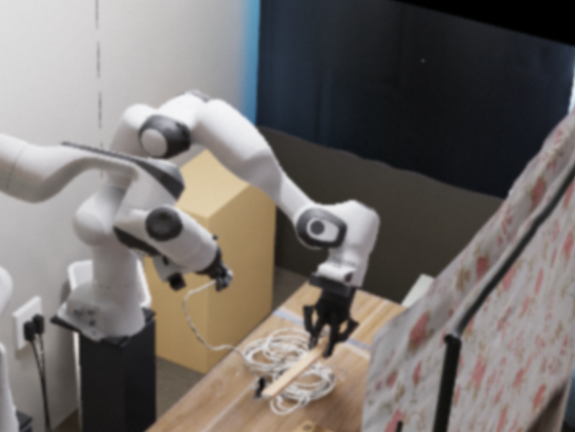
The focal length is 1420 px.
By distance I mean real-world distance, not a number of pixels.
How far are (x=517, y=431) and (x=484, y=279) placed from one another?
759 mm

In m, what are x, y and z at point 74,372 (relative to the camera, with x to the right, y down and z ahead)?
(-0.685, 0.505, 4.570)

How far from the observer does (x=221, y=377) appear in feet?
11.173

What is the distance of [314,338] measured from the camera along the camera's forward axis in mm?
3145

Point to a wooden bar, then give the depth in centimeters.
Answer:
[309,361], 308.3 centimeters

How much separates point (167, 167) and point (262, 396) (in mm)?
533

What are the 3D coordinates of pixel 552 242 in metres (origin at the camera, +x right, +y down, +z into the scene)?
(0.566, 0.056, 3.022)

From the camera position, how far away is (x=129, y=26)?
4270mm

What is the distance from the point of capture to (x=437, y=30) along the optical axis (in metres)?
4.649

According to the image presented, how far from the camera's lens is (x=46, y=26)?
153.66 inches

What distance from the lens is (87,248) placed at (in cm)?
442.0

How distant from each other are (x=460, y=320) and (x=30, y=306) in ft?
7.573

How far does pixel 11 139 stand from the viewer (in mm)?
2778

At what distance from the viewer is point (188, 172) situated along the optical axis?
4.745m

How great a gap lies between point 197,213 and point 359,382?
4.163ft
